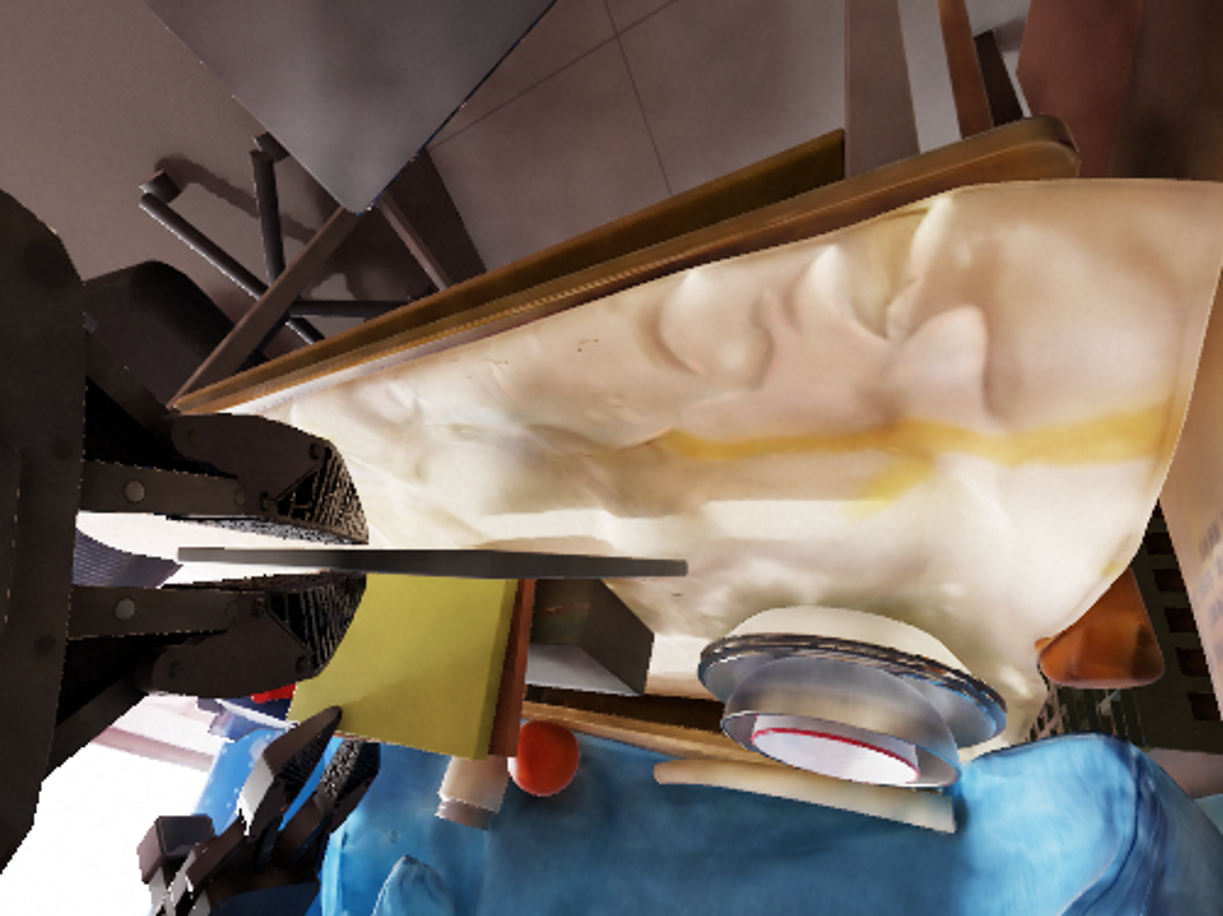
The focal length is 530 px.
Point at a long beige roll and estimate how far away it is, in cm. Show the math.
Position in the image: (755, 775)
Edges: (659, 764), (954, 814)
Size in pixels = √((954 − 659)² + (814 − 764)²) = 299 px
Real size ≈ 22.3 cm
Depth = focal length × real size / size in pixels = 530 × 22.3 / 299 = 39.5 cm
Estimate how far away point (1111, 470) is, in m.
0.137
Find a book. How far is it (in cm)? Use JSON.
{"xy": [552, 560], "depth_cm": 15.8}
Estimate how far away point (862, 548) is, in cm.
24.9
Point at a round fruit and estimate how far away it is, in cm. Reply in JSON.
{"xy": [560, 748], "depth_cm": 50.2}
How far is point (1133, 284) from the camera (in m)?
0.111
